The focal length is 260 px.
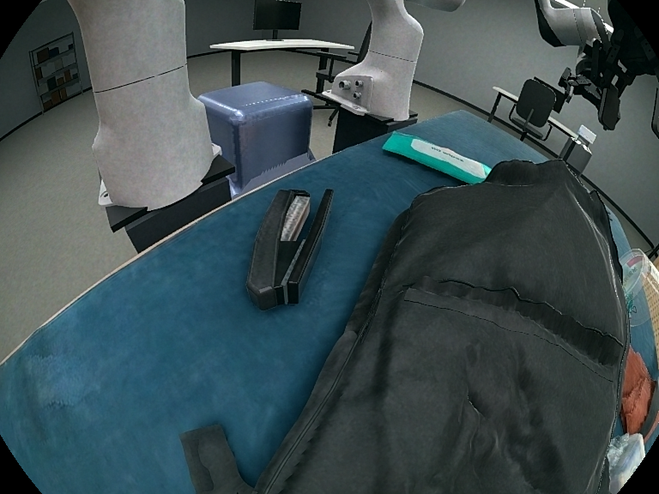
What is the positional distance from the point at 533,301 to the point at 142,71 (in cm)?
37.2

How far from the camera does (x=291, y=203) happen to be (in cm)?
24.5

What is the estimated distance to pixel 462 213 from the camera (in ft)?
0.64

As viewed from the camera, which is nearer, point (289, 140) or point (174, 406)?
point (174, 406)

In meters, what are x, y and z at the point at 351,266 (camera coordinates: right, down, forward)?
(0.019, 0.017, 0.232)

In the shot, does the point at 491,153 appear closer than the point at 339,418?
No

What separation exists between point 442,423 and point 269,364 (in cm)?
11.7

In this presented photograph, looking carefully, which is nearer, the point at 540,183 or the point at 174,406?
the point at 174,406

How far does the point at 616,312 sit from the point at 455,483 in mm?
201

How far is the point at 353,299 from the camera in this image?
20.9 cm

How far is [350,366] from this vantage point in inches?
5.52

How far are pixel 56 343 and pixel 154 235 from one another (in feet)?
0.55

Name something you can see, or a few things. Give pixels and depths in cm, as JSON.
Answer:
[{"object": "black stapler", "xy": [275, 286], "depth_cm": 17.6}]

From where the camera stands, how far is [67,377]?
0.11 metres

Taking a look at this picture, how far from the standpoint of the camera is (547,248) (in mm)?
150

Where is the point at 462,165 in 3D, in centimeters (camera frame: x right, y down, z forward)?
(21.4, -13.1, 37.0)

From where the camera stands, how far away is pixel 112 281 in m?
0.18

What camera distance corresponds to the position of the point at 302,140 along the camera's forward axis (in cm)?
54.2
